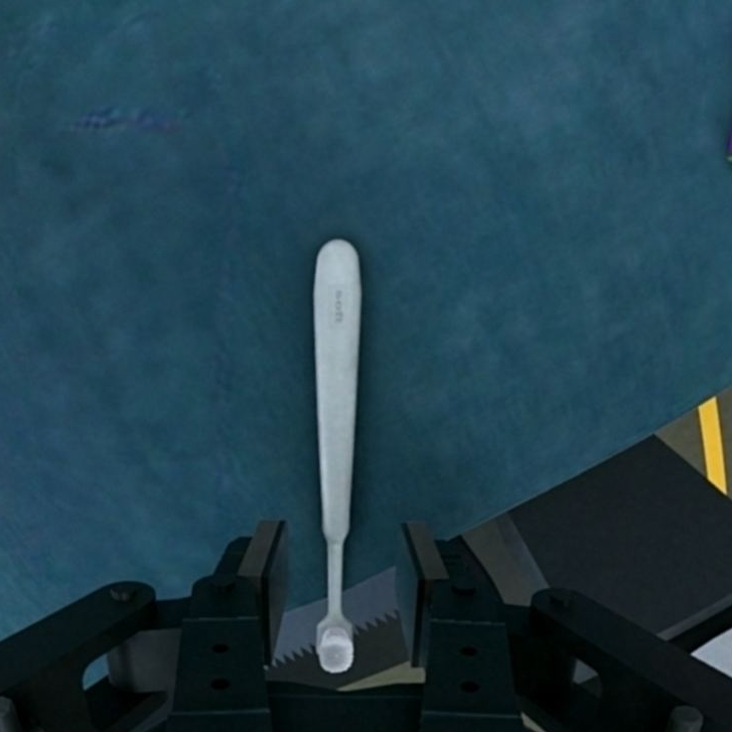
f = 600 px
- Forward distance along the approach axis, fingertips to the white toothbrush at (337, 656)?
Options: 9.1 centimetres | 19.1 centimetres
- 9.1 centimetres
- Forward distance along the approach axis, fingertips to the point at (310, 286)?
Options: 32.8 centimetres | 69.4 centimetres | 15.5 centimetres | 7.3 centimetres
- 7.3 centimetres
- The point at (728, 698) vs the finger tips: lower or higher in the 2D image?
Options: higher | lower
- lower
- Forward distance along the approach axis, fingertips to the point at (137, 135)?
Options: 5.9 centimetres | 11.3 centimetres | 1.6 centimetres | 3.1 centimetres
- 5.9 centimetres
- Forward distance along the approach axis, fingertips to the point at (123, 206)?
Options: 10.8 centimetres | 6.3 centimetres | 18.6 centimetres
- 6.3 centimetres
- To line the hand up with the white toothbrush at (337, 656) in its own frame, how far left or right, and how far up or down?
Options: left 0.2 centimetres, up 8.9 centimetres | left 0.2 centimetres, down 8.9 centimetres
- left 0.2 centimetres, down 8.9 centimetres
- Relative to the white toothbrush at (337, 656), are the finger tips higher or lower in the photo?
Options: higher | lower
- higher
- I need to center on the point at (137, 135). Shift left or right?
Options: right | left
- left
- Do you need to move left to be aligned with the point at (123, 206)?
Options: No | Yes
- Yes
